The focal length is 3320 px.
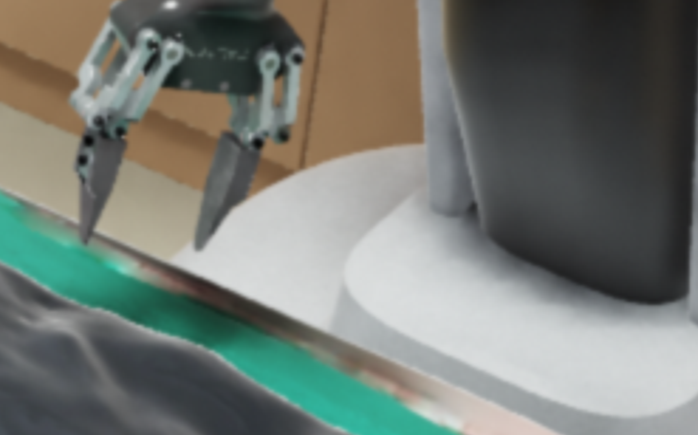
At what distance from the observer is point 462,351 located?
6.548ft

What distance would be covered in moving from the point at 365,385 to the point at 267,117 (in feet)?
0.544

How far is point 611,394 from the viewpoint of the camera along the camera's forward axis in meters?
1.976

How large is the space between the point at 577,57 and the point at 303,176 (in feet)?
1.570

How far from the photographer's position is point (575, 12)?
1.819 meters

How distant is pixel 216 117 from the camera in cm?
262.6

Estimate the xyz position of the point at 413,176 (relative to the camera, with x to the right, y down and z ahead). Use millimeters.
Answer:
(45, -28, 2289)

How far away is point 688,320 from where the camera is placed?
2.049 meters

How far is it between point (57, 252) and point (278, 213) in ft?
1.766

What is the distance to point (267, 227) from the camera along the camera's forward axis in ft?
7.278

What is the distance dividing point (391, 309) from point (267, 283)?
15.9 centimetres

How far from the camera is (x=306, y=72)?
255.8cm

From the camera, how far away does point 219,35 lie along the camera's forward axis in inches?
60.19

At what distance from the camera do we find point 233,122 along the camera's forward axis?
1580mm

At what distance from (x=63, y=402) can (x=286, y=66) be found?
0.623 ft

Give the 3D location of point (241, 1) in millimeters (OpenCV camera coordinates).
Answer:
(-49, -98, 1510)

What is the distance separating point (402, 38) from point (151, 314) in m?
0.857

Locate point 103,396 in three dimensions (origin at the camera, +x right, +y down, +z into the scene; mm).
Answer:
(-112, 82, 1518)
